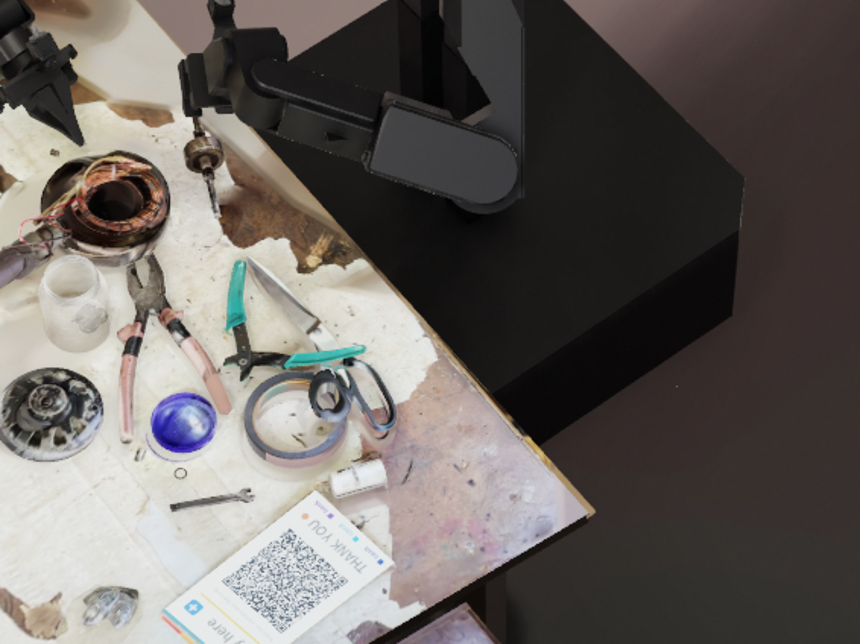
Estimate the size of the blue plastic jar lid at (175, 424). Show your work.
Physical size: about 7.5 cm
Edges: (152, 429), (217, 416)
Size in pixels = sqrt((217 - 152)^2 + (429 - 416)^2) = 66 px
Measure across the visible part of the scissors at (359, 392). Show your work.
Physical size: about 9.8 cm
Edges: (310, 383), (393, 399)
Size in pixels = sqrt((393 - 310)^2 + (399 - 383)^2) = 85 px
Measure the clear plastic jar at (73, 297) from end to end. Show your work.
Physical size: about 11.5 cm
Edges: (67, 255), (83, 352)
Size in pixels = sqrt((83 - 67)^2 + (352 - 255)^2) = 98 px
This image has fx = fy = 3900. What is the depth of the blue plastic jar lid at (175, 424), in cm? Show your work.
Depth = focal length * physical size / size in pixels = 3900 * 7.5 / 66 = 443.2 cm
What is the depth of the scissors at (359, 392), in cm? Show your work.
Depth = focal length * physical size / size in pixels = 3900 * 9.8 / 85 = 449.6 cm
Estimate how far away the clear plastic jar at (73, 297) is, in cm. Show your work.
Depth = focal length * physical size / size in pixels = 3900 * 11.5 / 98 = 457.7 cm
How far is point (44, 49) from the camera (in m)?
4.403
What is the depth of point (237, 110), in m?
4.397
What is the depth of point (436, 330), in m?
5.139
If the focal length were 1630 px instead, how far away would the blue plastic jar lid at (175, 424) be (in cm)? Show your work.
Depth = focal length * physical size / size in pixels = 1630 * 7.5 / 66 = 185.2 cm
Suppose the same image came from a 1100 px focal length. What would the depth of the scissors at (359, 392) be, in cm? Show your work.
Depth = focal length * physical size / size in pixels = 1100 * 9.8 / 85 = 126.8 cm
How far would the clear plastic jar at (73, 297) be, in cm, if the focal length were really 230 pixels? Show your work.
Depth = focal length * physical size / size in pixels = 230 * 11.5 / 98 = 27.0 cm
